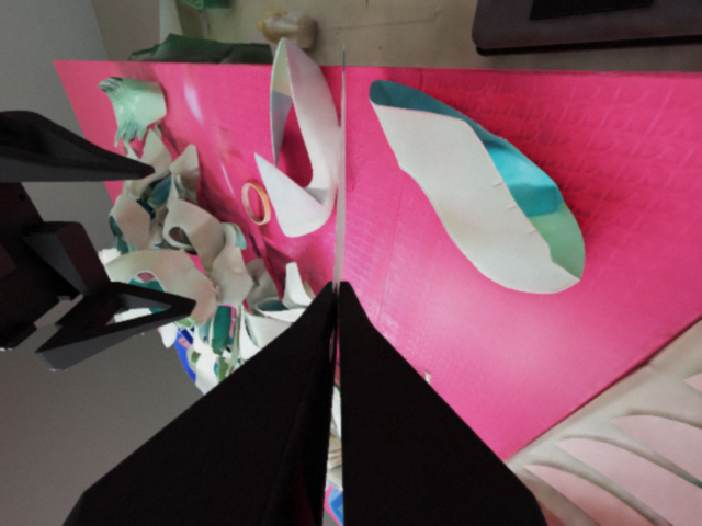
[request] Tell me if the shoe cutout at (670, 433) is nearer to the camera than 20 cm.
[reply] no
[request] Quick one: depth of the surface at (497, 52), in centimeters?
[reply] 73.0 cm
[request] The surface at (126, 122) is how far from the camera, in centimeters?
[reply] 68.5 cm
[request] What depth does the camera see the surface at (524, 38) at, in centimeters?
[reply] 62.8 cm
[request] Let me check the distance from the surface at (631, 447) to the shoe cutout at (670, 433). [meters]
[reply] 0.047 m
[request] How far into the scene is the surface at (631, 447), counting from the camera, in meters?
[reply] 0.269 m
